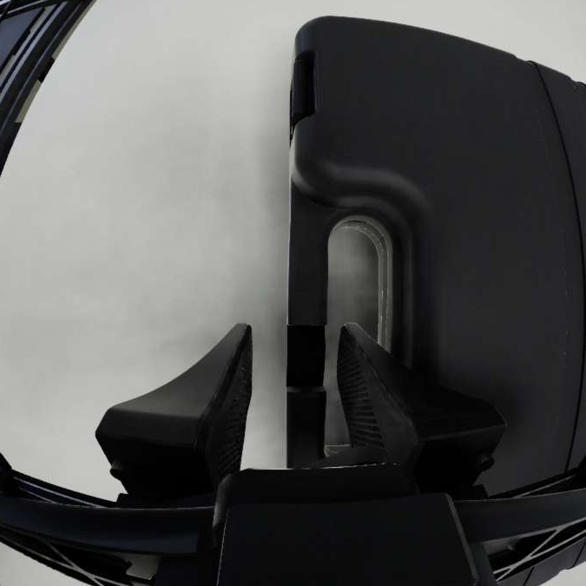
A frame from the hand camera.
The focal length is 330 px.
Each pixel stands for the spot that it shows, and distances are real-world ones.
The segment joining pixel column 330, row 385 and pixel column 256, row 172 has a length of 10.7 centimetres.
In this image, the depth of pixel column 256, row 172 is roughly 15.4 centimetres.
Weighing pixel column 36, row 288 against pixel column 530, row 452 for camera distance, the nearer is pixel column 530, row 452.
